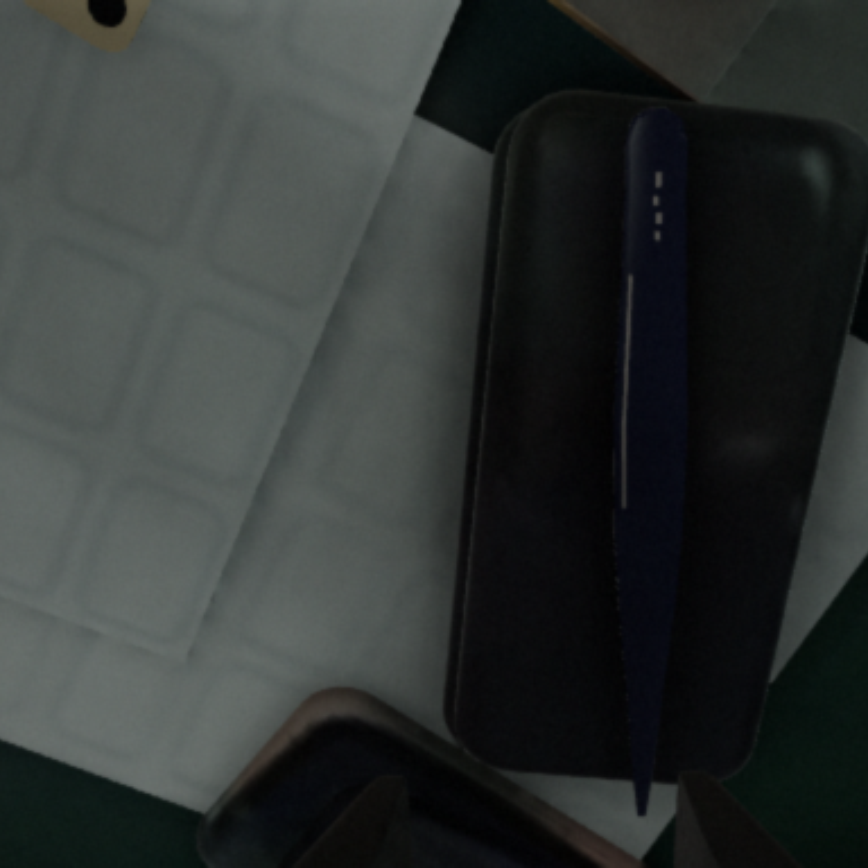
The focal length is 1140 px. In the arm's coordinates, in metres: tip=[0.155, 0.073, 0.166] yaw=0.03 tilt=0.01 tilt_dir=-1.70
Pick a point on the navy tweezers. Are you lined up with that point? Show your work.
Navy tweezers: pixel (658, 430)
Spot straight below the gripper: (539, 486)
Offset right in the image ~ 0.018 m
Offset up in the image ~ 0.011 m
Image right, in the arm's axes = (cos(yaw), sin(yaw)) = (cos(0.03), sin(0.03)) = (1.000, 0.030)
Image up, in the arm's axes = (-sin(yaw), cos(yaw)) = (-0.030, 1.000)
Move = offset right * image right + offset up * image up = 0.018 * (1.000, 0.030) + 0.011 * (-0.030, 1.000) = (0.018, 0.012) m
New position = tip + move = (0.155, 0.073) + (0.018, 0.012) = (0.173, 0.085) m
Distance to move = sqrt(0.018**2 + 0.012**2) = 0.022 m
Lined up (within 0.02 m)? 0.022 >= 0.02, so no
